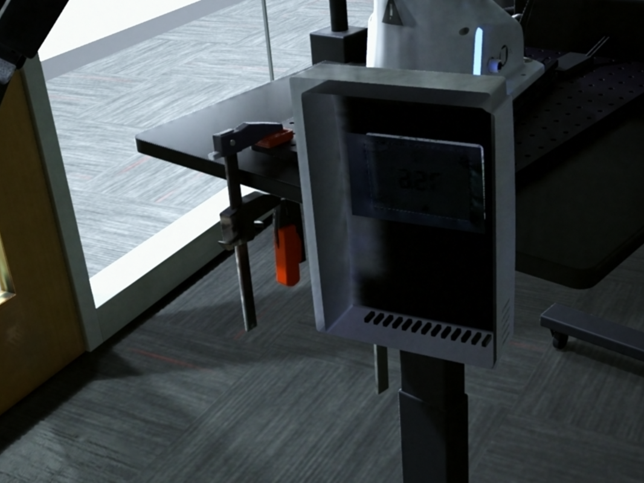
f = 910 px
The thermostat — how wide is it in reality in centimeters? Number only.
8.8
